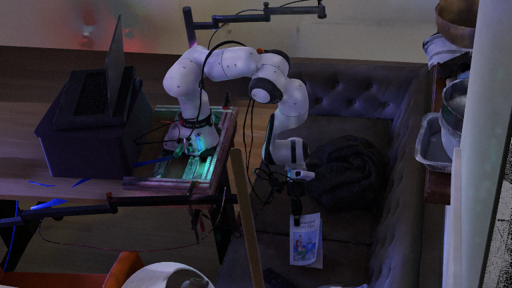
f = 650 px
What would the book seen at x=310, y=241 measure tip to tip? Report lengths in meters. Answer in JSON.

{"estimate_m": 0.20}

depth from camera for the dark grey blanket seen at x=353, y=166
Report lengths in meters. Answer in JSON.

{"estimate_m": 2.77}

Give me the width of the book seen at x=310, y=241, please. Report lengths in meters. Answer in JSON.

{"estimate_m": 0.12}

